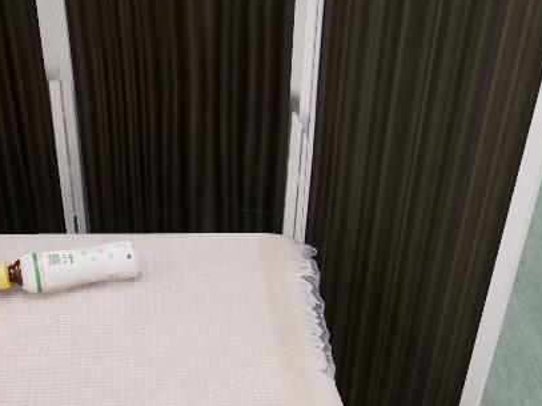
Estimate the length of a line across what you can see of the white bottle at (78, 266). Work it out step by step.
True size: about 20.1 cm
Edge pixels: (9, 276), (138, 259)
Size in pixels = sqrt((138 - 9)^2 + (276 - 259)^2) = 130 px
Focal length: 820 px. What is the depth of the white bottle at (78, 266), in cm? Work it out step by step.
Depth = focal length * true size / size in pixels = 820 * 20.1 / 130 = 126.8 cm
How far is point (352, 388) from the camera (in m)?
1.808
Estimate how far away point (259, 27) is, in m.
1.477
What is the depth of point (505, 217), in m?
1.323
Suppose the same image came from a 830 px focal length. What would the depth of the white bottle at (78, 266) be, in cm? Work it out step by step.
Depth = focal length * true size / size in pixels = 830 * 20.1 / 130 = 128.3 cm
